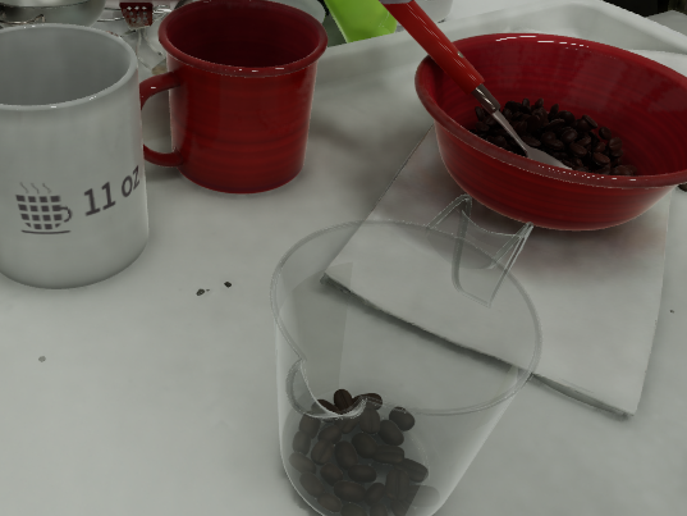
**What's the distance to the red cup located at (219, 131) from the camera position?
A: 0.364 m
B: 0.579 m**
A

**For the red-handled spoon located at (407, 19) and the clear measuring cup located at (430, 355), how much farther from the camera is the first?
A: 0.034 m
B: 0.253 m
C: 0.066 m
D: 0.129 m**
D

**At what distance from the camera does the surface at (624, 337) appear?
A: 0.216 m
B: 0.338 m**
B

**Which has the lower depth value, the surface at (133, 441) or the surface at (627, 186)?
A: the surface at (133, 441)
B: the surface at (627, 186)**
A

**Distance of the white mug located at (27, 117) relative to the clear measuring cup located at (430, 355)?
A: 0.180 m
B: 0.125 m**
A

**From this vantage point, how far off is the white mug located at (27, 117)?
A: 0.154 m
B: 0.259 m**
B

